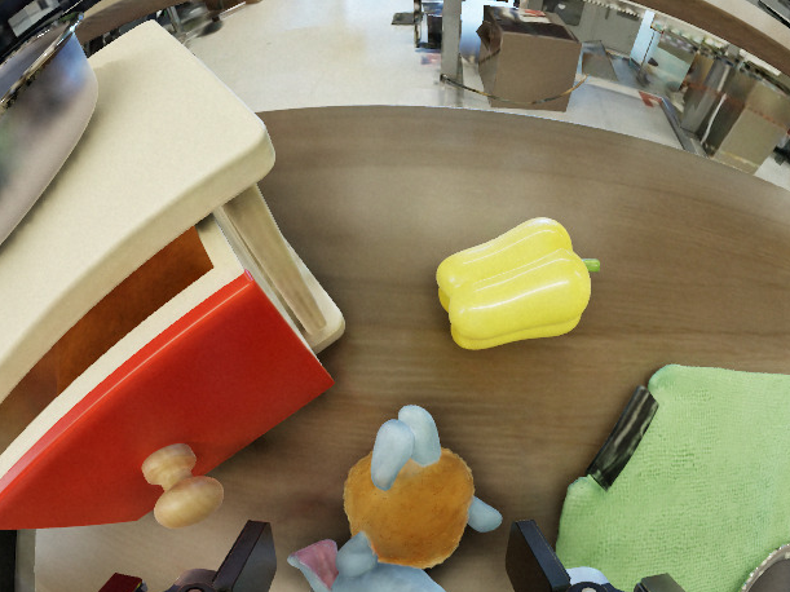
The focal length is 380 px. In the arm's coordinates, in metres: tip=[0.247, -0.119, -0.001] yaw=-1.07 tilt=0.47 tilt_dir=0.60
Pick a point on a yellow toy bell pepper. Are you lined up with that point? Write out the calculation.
Yellow toy bell pepper: pixel (550, 278)
Where the gripper would land: (393, 528)
Offset right in the image ≈ 0.058 m
Offset up in the image ≈ 0.085 m
Image right, in the arm's axes = (cos(yaw), sin(yaw)) = (cos(-1.07), sin(-1.07)) = (0.480, -0.877)
Image up, in the arm's axes = (-sin(yaw), cos(yaw)) = (0.877, 0.480)
Move = offset right × image right + offset up × image up = 0.058 × (0.480, -0.877) + 0.085 × (0.877, 0.480) = (0.102, -0.010) m
Goal = tip + move = (0.247, -0.119) + (0.102, -0.010) = (0.349, -0.129) m
Distance to move = √(0.102² + (-0.010)²) = 0.102 m
Lined up (within 0.02 m)? 0.102 ≥ 0.02, so no
